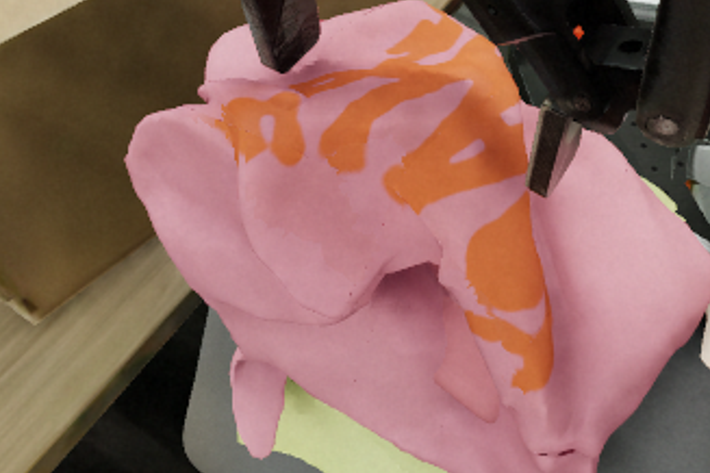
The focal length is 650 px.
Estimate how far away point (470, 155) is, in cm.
17.9
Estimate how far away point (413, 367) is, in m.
0.25
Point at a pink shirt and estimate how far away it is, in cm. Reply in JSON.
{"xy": [318, 231], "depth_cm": 18.0}
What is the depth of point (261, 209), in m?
0.17
